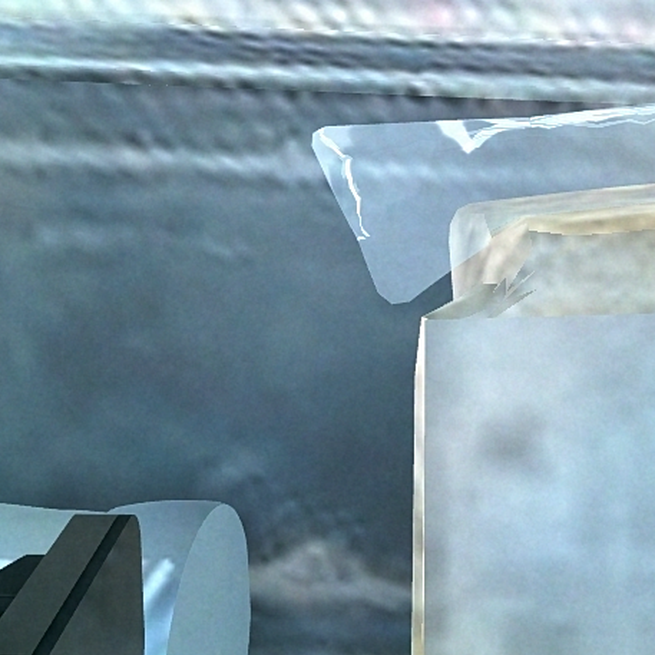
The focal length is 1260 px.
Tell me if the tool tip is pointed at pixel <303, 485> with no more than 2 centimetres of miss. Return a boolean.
false
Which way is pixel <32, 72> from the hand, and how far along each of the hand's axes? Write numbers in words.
seven centimetres to the left, six centimetres up, nine centimetres forward
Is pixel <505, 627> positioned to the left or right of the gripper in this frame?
right
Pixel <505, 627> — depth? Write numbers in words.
twenty-one centimetres
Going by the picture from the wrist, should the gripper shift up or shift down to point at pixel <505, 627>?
down
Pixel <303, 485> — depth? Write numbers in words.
twenty-five centimetres
